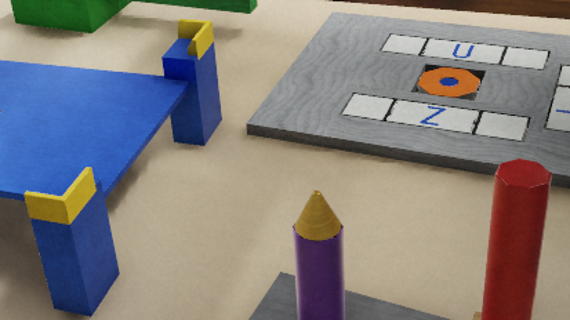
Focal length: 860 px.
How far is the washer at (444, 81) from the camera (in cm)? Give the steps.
Real size ~ 4.0 cm
Edge pixels: (420, 78), (478, 86)
Size in pixels = sqrt((478 - 420)**2 + (86 - 78)**2) = 59 px
Distance from the camera = focal length * real size / size in pixels = 860 * 4.0 / 59 = 58.3 cm
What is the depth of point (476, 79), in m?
0.604
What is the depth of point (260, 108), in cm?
60.0
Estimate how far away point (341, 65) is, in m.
0.641
